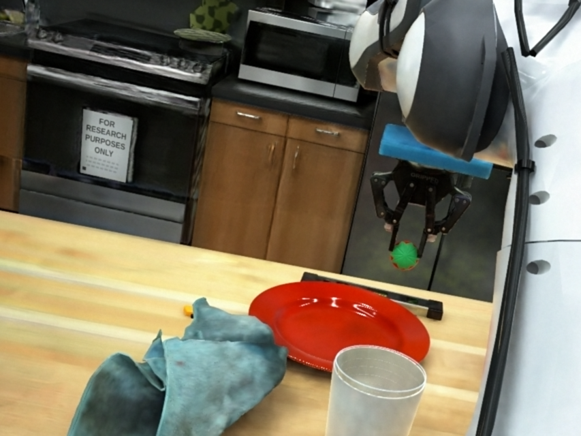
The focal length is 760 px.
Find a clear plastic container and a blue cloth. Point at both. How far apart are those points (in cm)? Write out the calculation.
Clear plastic container: pixel (398, 376), depth ≈ 83.5 cm
Blue cloth: pixel (202, 398), depth ≈ 80.9 cm
Gap in the image plane ≈ 21.0 cm
Depth gap = 83.5 - 80.9 = 2.6 cm
Straight-line distance = √(gap in the image plane² + depth gap²) = √(21.0² + 2.6²) = 21.2 cm
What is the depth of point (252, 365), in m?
0.865
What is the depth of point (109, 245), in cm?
123.4
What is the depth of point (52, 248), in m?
1.185
